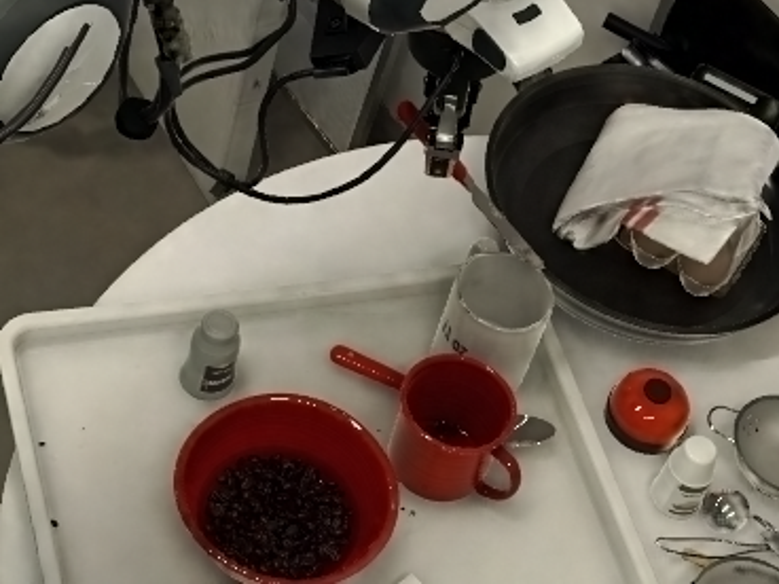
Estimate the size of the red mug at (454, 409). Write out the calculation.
Real size ≈ 11.2 cm
Opposite edges: (454, 353), (454, 501)
Apparent size = 501 - 353 = 148 px
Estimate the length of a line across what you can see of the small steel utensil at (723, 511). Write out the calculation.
Real size ≈ 3.7 cm
Opposite edges: (702, 511), (748, 511)
Apparent size = 748 - 702 = 46 px
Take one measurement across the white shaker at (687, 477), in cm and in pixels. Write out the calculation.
Real size ≈ 3.9 cm
Opposite edges: (663, 465), (708, 488)
Apparent size = √((708 - 663)² + (488 - 465)²) = 51 px
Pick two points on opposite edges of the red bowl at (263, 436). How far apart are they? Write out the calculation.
Real size ≈ 16.5 cm
Opposite edges: (173, 488), (397, 488)
Apparent size = 397 - 173 = 224 px
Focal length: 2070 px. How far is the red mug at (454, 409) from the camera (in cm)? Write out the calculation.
Distance from the camera = focal length × real size / apparent size = 2070 × 11.2 / 148 = 156.6 cm
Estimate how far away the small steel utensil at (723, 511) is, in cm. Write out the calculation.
Distance from the camera = focal length × real size / apparent size = 2070 × 3.7 / 46 = 166.5 cm
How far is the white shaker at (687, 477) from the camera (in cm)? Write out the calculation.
Distance from the camera = focal length × real size / apparent size = 2070 × 3.9 / 51 = 158.3 cm
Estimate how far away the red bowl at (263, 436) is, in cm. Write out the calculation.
Distance from the camera = focal length × real size / apparent size = 2070 × 16.5 / 224 = 152.5 cm
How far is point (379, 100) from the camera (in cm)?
270.5
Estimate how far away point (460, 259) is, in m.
1.782
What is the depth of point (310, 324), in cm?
168.4
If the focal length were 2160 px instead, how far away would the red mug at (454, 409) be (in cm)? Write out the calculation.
Distance from the camera = focal length × real size / apparent size = 2160 × 11.2 / 148 = 163.5 cm
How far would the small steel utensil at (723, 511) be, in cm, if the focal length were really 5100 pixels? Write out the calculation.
Distance from the camera = focal length × real size / apparent size = 5100 × 3.7 / 46 = 410.2 cm
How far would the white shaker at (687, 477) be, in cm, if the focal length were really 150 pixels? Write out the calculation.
Distance from the camera = focal length × real size / apparent size = 150 × 3.9 / 51 = 11.5 cm
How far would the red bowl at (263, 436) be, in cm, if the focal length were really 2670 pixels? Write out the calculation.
Distance from the camera = focal length × real size / apparent size = 2670 × 16.5 / 224 = 196.7 cm
